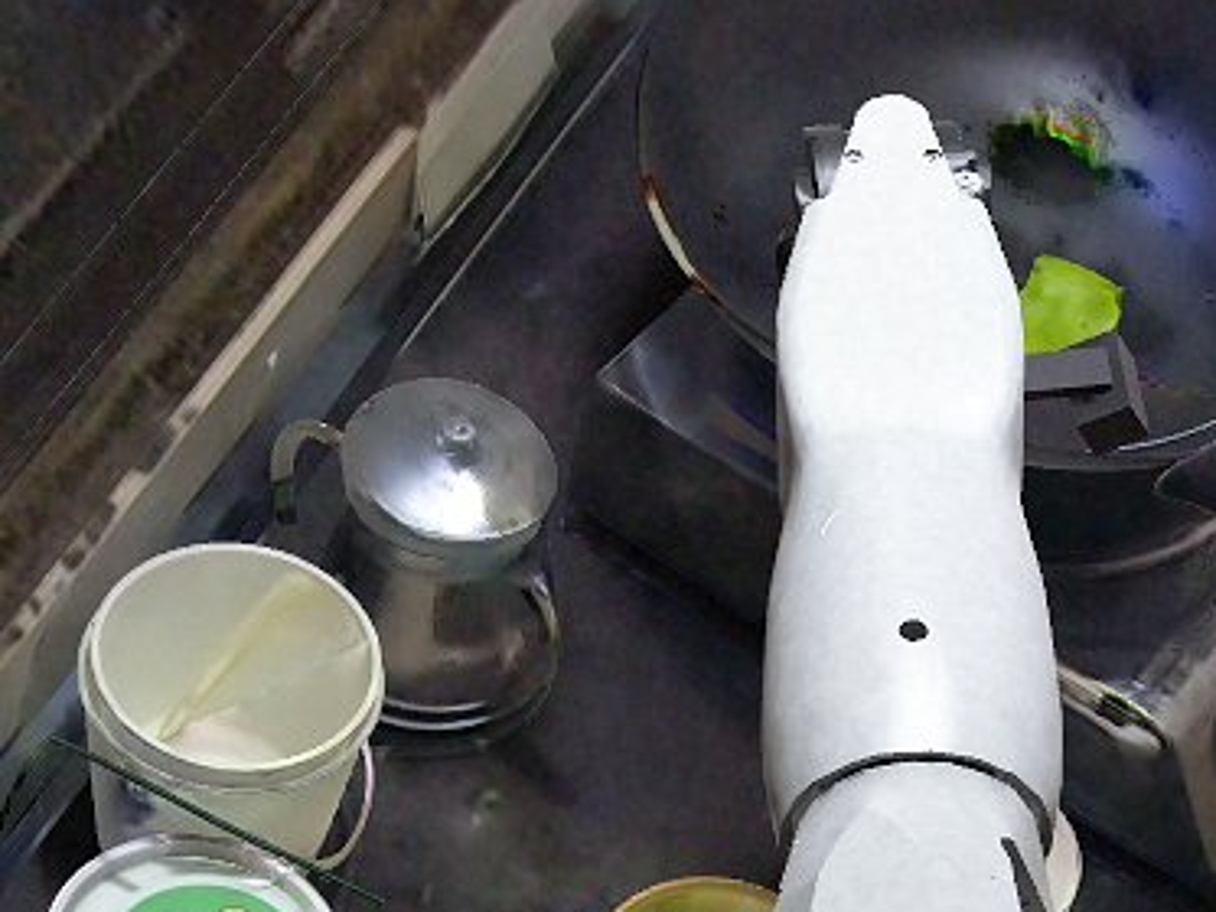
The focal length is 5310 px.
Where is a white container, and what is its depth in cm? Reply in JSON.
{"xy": [193, 623], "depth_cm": 235.2}
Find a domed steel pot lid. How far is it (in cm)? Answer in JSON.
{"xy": [480, 499], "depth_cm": 235.0}
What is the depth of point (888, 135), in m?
2.016
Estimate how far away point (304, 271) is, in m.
2.469
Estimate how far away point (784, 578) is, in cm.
188.8
